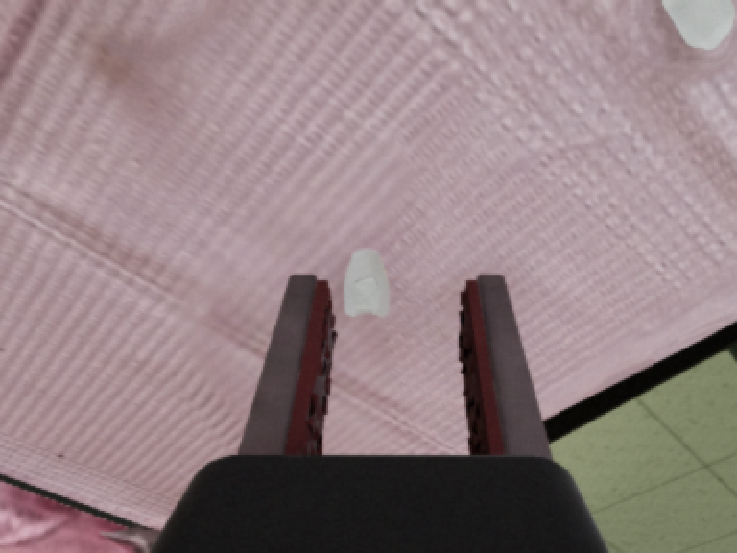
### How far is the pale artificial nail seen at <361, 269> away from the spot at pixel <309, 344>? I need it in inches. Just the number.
1.5

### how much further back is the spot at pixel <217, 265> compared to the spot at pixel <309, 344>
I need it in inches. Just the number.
1.5

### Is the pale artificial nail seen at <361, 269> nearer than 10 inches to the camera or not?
Yes.

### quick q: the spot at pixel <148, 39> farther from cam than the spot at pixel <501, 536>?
Yes.

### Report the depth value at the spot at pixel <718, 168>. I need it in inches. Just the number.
4.5

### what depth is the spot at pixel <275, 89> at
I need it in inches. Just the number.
4.3

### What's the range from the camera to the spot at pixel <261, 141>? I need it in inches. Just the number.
4.6

